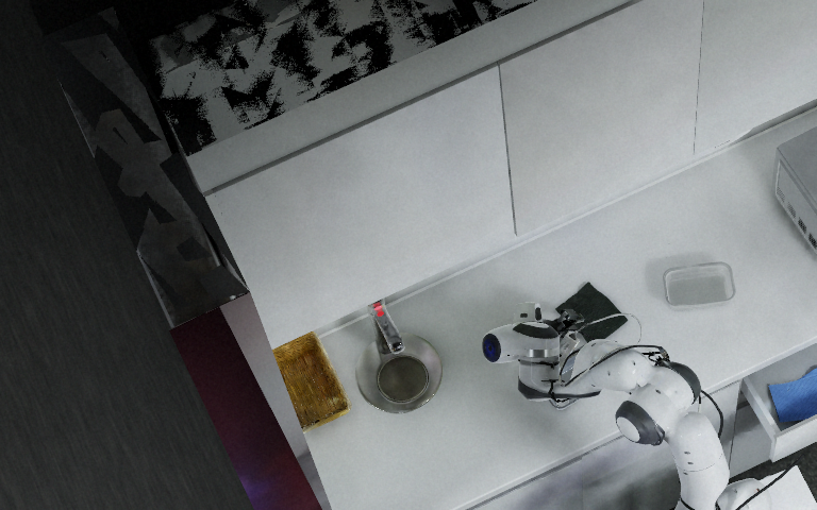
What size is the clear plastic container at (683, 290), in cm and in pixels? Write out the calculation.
Actual size ≈ 17.7 cm
Edge pixels: (663, 290), (734, 281)
Size in the image = √((734 − 663)² + (290 − 281)²) = 72 px
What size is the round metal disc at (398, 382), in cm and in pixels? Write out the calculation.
Actual size ≈ 11.9 cm
Edge pixels: (386, 395), (419, 362)
Size in the image = √((419 − 386)² + (395 − 362)²) = 47 px
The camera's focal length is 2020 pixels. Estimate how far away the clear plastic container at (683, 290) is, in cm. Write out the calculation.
Depth = focal length × actual size ÷ size in the image = 2020 × 17.7 ÷ 72 = 496.6 cm
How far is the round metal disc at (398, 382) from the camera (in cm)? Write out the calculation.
Depth = focal length × actual size ÷ size in the image = 2020 × 11.9 ÷ 47 = 511.4 cm
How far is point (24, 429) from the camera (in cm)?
610.9
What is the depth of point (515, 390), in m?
5.044
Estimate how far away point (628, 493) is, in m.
5.403
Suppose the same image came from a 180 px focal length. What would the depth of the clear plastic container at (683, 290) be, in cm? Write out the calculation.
Depth = focal length × actual size ÷ size in the image = 180 × 17.7 ÷ 72 = 44.2 cm
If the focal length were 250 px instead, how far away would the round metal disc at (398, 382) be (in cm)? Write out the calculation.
Depth = focal length × actual size ÷ size in the image = 250 × 11.9 ÷ 47 = 63.3 cm
